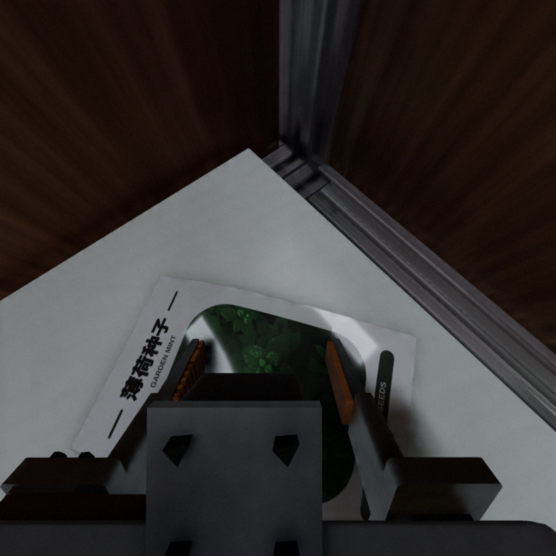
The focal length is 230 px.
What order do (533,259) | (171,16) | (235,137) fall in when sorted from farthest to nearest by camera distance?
(235,137) → (533,259) → (171,16)

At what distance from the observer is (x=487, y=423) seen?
129 millimetres

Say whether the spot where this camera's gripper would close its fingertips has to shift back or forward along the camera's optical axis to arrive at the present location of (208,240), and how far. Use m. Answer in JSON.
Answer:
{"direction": "forward", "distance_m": 0.039}

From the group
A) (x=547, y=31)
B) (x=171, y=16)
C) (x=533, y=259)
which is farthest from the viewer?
(x=533, y=259)

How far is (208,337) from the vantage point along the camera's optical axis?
14.0 centimetres

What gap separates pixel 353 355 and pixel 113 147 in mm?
196

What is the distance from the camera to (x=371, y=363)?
13.6cm

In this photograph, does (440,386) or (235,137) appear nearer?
(440,386)

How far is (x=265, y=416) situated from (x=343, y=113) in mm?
236

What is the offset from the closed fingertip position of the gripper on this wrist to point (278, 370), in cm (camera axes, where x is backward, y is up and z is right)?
(-0.5, -1.3, 0.7)

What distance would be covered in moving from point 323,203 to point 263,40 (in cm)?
11.8

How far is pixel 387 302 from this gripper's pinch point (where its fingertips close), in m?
0.086

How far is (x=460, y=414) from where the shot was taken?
13.0cm

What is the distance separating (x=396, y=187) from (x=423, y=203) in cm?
2.7

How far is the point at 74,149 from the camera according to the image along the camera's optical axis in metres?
0.132

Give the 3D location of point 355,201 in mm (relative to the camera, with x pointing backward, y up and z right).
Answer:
(-233, 78, 79)

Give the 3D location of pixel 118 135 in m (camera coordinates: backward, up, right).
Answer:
(-0.140, 0.087, -0.098)

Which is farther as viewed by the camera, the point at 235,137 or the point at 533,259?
the point at 235,137

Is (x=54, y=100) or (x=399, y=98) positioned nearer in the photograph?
(x=54, y=100)

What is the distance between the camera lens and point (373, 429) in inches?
3.02

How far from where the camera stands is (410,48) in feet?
0.443

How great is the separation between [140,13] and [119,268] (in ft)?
0.455

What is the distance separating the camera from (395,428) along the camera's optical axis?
0.124 m

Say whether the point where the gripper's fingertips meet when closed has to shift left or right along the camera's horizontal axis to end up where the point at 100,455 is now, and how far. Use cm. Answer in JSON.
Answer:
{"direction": "left", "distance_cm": 8.7}

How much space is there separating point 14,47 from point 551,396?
34.3cm

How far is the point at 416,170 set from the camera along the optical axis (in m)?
0.178

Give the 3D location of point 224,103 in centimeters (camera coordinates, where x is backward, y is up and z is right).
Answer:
(-16.9, 12.9, -3.9)
